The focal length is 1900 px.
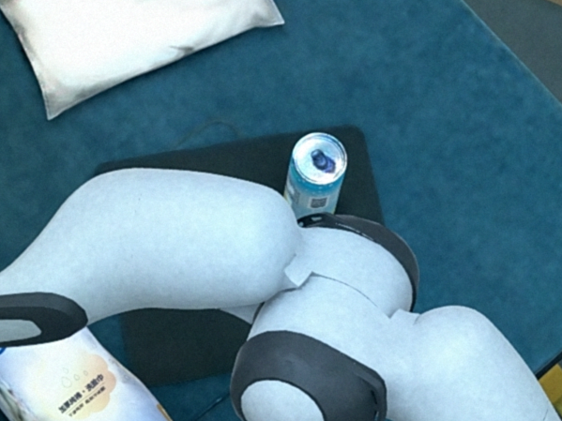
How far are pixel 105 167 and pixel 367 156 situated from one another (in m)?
0.280

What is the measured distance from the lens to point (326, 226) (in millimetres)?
1519

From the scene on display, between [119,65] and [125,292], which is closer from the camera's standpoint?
[125,292]

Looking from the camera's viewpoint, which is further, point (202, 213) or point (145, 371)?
point (145, 371)

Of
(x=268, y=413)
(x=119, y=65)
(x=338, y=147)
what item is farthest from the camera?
(x=119, y=65)

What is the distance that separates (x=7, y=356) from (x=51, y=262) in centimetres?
38.5

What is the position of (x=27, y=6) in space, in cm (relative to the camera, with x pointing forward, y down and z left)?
(203.5, -21.7, 26.9)

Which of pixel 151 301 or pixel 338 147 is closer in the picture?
pixel 151 301

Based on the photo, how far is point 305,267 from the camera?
1477 millimetres

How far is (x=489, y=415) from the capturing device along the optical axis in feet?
4.737

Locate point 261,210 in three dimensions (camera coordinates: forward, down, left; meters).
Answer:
(1.448, 0.000, 0.015)

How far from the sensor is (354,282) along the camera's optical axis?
147.5 centimetres

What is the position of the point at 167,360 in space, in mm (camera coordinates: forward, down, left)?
(1962, 155, 117)

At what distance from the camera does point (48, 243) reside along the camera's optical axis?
1.491m

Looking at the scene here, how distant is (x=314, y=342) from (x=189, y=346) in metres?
0.560

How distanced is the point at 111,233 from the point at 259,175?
574 mm

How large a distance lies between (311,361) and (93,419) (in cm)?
47.2

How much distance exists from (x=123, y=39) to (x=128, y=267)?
598 mm

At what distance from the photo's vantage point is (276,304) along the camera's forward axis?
1467 mm

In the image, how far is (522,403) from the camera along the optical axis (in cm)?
145.7

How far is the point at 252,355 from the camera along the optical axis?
4.688 feet

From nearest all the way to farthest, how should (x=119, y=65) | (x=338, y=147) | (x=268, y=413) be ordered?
1. (x=268, y=413)
2. (x=338, y=147)
3. (x=119, y=65)

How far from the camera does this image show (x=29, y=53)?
2.027 m
